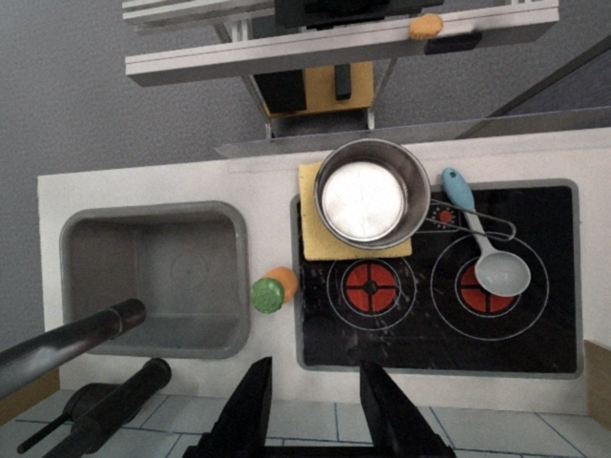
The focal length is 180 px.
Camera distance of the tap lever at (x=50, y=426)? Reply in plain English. The camera sees the tap lever at (x=50, y=426) at a depth of 15.5 centimeters.
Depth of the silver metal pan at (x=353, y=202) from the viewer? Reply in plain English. The z-distance from the camera to the silver metal pan at (x=353, y=202) is 17.6 centimeters.
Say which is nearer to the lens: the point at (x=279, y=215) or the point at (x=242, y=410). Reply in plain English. Measured from the camera, the closer of the point at (x=279, y=215) and the point at (x=242, y=410) is the point at (x=242, y=410).
